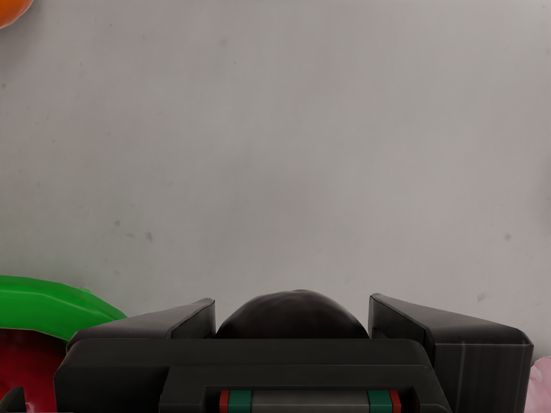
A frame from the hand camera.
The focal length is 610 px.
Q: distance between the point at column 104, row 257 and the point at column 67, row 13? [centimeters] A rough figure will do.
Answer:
12
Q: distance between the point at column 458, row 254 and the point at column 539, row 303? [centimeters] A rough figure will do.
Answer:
7
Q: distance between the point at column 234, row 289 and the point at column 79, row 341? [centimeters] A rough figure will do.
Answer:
24
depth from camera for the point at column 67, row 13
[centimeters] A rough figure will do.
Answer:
29
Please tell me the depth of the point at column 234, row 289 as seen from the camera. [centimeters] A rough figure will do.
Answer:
35
